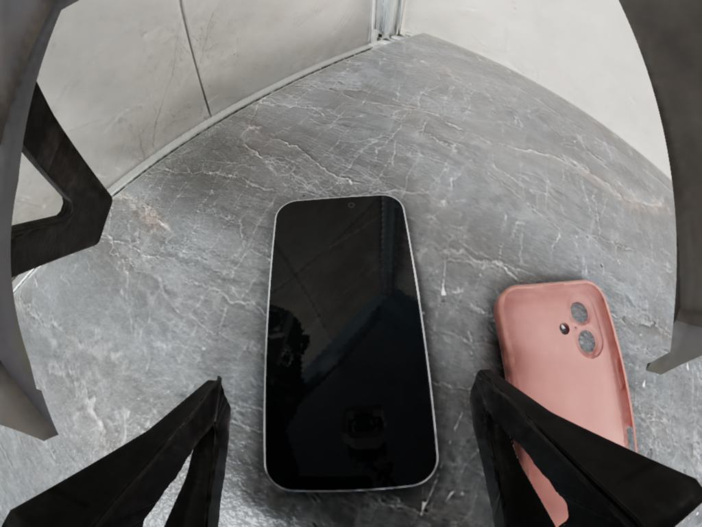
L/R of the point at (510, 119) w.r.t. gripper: right
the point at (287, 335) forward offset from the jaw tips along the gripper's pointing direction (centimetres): 4
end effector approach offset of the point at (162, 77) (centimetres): 23
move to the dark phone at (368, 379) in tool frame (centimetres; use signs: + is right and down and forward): (1, 2, 2)
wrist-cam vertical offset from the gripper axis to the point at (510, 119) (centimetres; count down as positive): -8
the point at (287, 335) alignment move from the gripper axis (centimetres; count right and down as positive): (-3, 1)
